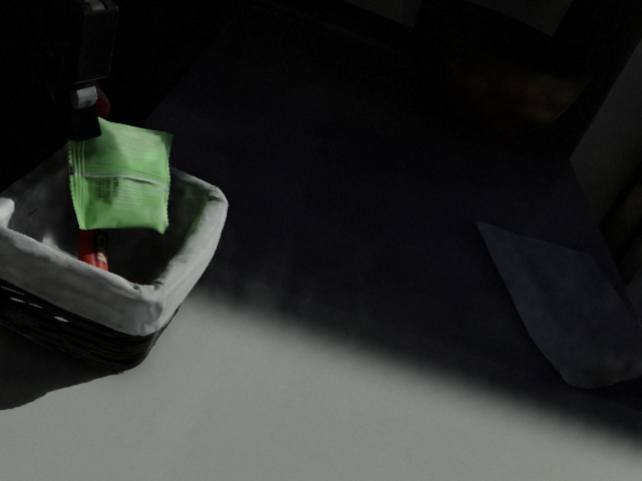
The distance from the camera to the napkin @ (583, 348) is 76.8 centimeters.
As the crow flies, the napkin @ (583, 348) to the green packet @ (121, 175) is 52.0 centimeters.
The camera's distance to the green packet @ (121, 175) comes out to 54.0 centimeters.
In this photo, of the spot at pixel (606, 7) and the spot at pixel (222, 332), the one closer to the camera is the spot at pixel (222, 332).
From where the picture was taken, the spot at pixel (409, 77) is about 133.6 centimeters away.
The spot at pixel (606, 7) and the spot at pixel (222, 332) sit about 110.4 centimeters from each other.
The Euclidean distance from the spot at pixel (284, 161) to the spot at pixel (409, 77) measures 53.2 centimeters.
